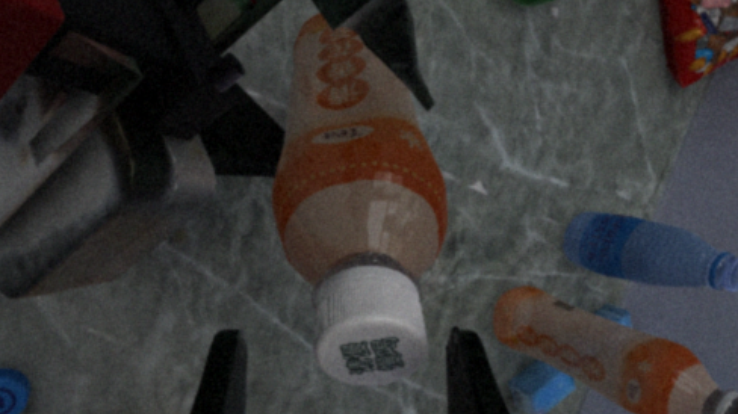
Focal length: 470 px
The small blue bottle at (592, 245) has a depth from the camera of 49 centimetres.
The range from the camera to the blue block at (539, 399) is 50 centimetres.
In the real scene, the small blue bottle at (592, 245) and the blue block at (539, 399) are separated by 17 centimetres, point to point.
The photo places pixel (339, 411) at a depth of 42 centimetres.
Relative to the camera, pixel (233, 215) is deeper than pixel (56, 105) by 28 centimetres.
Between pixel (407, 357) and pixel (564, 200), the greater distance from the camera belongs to pixel (564, 200).
